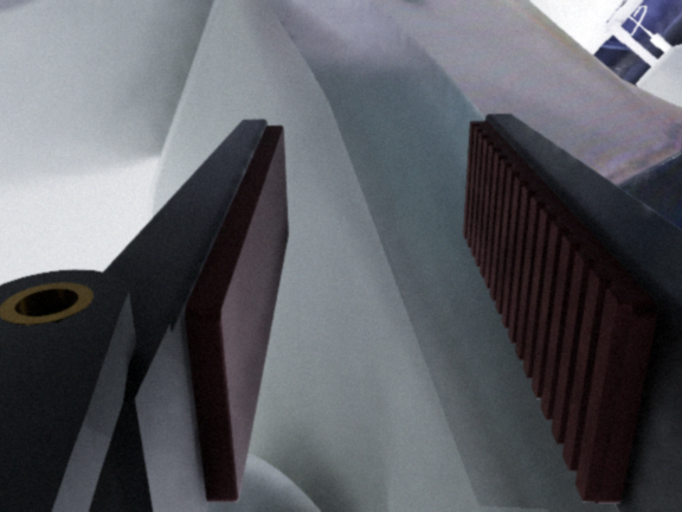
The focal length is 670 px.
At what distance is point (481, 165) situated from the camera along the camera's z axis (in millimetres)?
110

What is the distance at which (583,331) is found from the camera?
64 mm

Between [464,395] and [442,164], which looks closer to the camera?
[464,395]

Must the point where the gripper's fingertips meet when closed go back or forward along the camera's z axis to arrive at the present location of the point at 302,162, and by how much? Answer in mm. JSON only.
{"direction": "forward", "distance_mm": 65}

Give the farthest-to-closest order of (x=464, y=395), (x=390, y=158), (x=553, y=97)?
(x=553, y=97), (x=390, y=158), (x=464, y=395)

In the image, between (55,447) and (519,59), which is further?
(519,59)

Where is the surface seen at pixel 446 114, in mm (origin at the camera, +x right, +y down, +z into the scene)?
(30, -40, 194)

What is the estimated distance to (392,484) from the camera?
0.159m

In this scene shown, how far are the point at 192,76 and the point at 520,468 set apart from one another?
0.192m

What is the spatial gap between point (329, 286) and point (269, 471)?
0.049 metres

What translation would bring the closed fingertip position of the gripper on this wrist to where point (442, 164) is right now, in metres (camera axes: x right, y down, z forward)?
(0.021, -0.012, 0.061)

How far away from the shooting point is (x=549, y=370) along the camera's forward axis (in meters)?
0.074

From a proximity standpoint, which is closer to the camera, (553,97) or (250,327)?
(250,327)

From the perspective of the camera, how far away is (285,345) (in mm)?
194

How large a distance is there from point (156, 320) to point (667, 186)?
0.252 m

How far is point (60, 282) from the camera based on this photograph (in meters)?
0.047

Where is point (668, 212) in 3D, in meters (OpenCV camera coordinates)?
(0.117, -0.015, 0.247)

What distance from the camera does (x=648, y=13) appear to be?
653 millimetres

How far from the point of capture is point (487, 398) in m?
0.148

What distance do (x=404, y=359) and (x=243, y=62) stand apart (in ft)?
0.382

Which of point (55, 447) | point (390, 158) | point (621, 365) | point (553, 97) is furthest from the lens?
point (553, 97)

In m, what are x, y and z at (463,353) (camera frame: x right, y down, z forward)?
(0.027, 0.022, 0.152)

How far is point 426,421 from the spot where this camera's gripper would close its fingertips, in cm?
6.0

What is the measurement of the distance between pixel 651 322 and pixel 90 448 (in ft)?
0.145

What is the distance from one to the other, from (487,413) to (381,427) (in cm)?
2.8

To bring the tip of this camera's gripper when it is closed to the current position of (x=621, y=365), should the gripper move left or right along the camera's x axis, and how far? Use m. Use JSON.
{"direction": "right", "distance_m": 0.017}

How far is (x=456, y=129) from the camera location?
191mm
